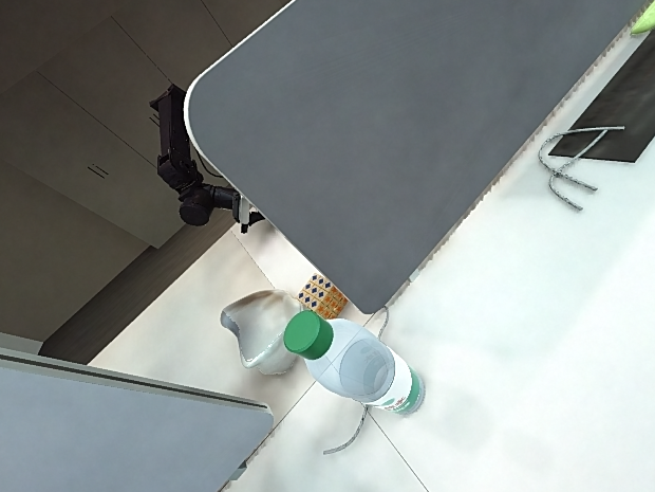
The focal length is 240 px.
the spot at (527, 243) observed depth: 31.8 centimetres
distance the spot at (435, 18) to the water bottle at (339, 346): 30.4 centimetres
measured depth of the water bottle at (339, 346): 15.9 centimetres
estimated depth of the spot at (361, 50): 20.9 centimetres
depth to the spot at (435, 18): 23.3 centimetres
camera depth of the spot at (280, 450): 33.2 centimetres
